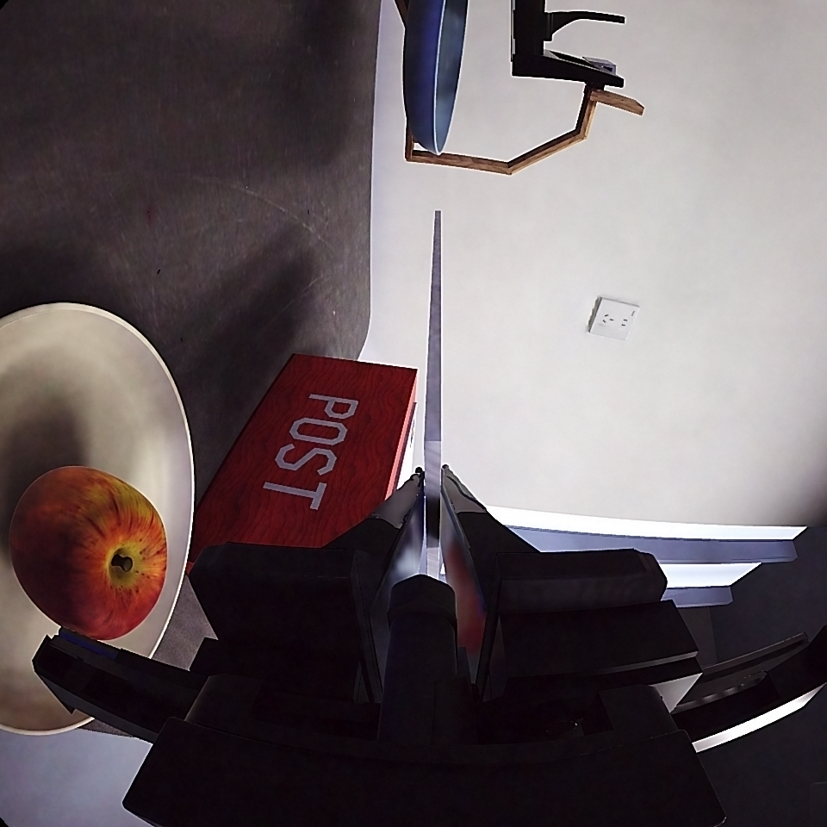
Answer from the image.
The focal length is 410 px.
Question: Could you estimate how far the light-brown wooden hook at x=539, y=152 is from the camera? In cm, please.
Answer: About 30.1 centimeters.

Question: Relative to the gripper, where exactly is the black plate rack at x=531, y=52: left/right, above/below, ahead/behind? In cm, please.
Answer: The fingertips need to go 6.3 centimeters to the right, 21.8 centimeters up and 15.7 centimeters forward.

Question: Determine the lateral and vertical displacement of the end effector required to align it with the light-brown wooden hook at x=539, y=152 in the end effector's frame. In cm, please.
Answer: The sideways and vertical offset from the gripper's axis to the light-brown wooden hook at x=539, y=152 is 8.9 centimeters to the right and 16.6 centimeters up.

